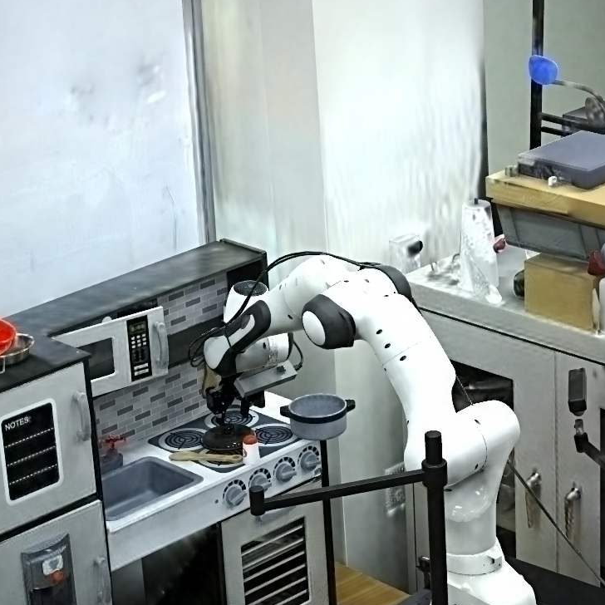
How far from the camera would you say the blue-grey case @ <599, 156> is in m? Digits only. 4.48
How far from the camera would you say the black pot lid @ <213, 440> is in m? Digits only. 4.48
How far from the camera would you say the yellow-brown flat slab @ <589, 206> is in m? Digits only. 4.36
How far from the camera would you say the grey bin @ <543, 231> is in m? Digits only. 4.49
